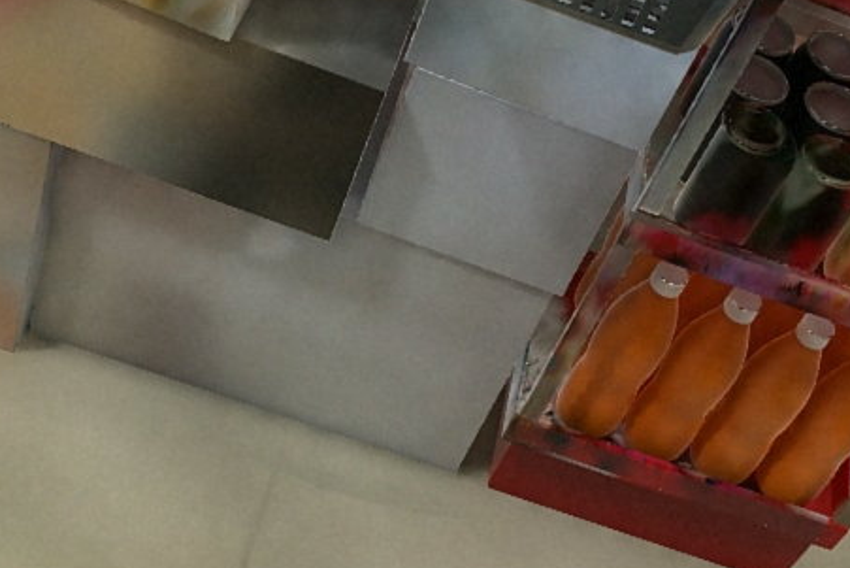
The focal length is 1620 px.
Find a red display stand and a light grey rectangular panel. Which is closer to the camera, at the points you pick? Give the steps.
Red display stand: pixel (698, 529), depth ≈ 160.7 cm
Light grey rectangular panel: pixel (564, 180), depth ≈ 131.3 cm
Compare the depths: 131.3 < 160.7
Closer to the camera: light grey rectangular panel
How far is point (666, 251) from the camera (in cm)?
130.9
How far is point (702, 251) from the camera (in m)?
1.303
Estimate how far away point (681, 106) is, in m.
1.425
